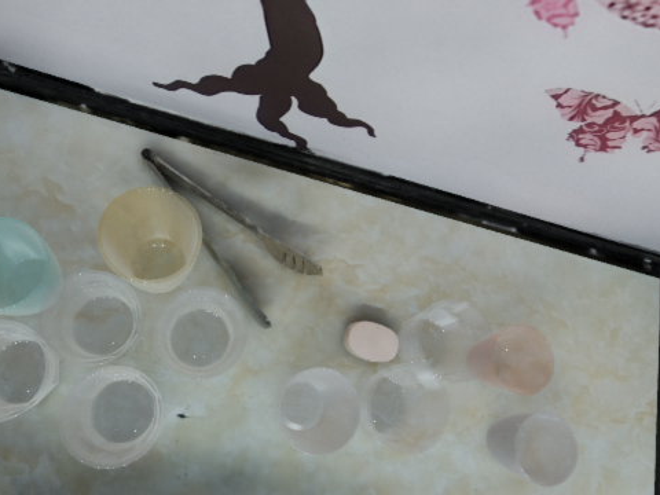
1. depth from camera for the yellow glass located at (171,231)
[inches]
22.1
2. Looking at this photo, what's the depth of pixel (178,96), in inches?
24.7
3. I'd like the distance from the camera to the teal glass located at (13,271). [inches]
21.6
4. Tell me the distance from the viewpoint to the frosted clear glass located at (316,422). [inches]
23.2
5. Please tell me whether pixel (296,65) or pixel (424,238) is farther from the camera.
pixel (424,238)
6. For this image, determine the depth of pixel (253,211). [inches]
24.8
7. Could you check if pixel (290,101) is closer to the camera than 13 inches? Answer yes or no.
No.
